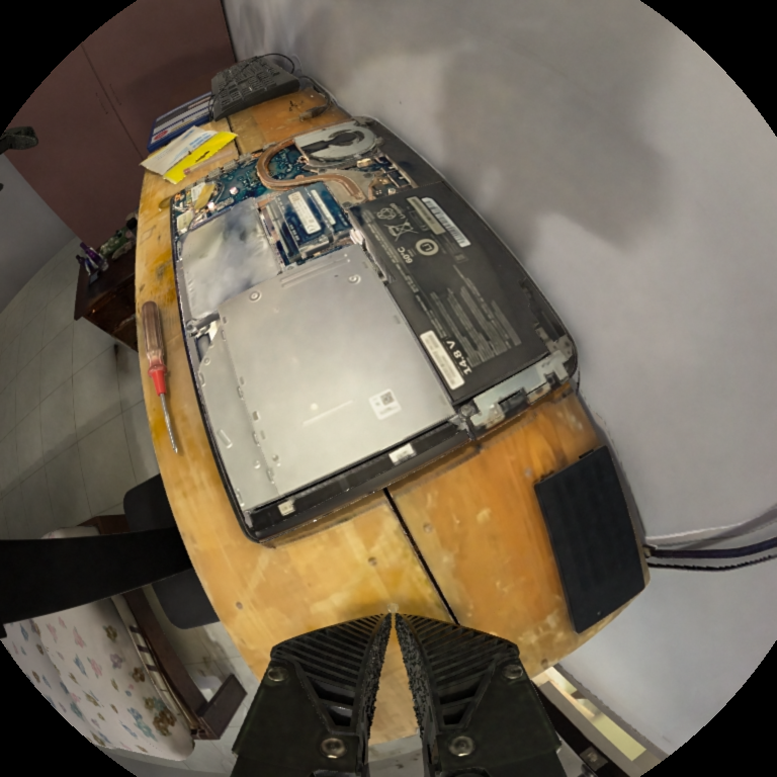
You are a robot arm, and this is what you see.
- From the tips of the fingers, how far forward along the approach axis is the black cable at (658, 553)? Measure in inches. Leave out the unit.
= 1.8
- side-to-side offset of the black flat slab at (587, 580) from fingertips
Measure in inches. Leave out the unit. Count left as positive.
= -4.8
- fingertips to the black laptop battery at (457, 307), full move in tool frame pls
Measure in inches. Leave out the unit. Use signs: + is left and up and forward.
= [-1.5, 5.3, 2.9]
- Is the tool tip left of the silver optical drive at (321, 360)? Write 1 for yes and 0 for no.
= 0
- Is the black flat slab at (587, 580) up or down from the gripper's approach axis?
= down
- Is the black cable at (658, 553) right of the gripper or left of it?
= right
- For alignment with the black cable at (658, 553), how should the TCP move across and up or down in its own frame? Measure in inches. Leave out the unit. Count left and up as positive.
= [-7.4, -1.2]
